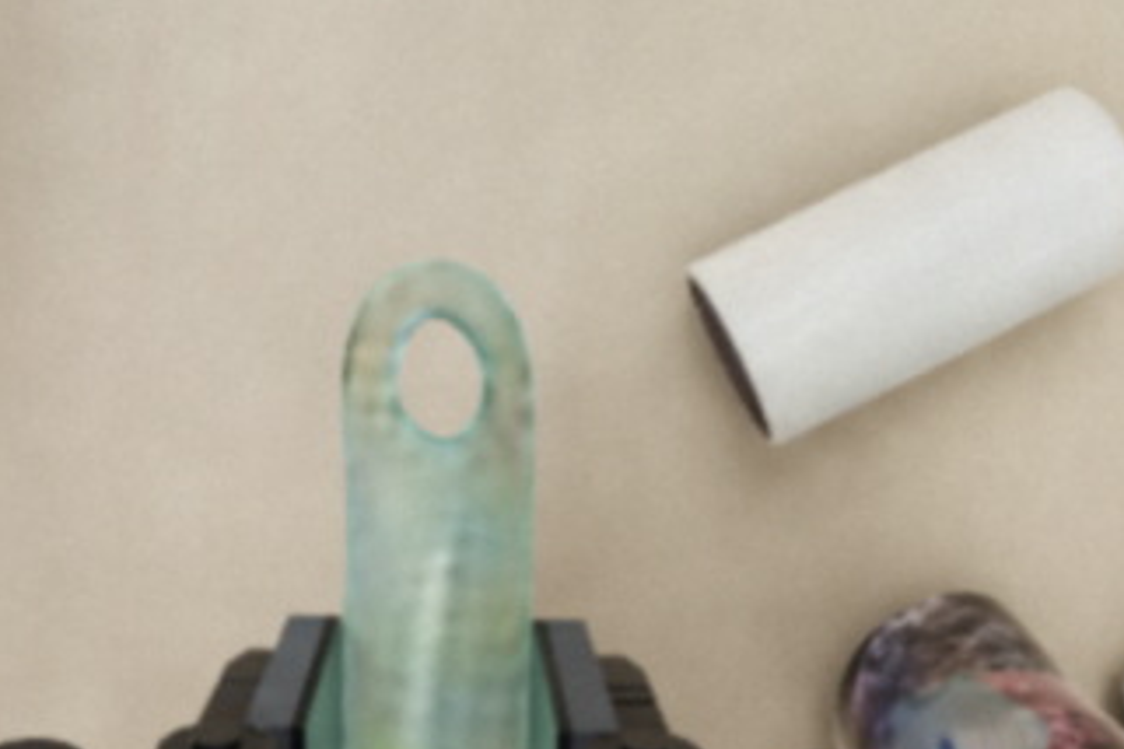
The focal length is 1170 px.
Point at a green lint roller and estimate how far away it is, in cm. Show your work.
Pixel: (446, 712)
Edge pixels: (343, 604), (531, 606)
Apparent size = sqrt((531 - 343)^2 + (606 - 604)^2) = 188 px
Real size ≈ 2.5 cm
Distance = focal length * real size / apparent size = 1170 * 2.5 / 188 = 15.6 cm
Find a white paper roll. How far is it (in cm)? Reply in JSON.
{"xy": [933, 246], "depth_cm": 22.0}
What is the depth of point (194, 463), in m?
0.287
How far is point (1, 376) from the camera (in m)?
0.283
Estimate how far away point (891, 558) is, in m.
0.283
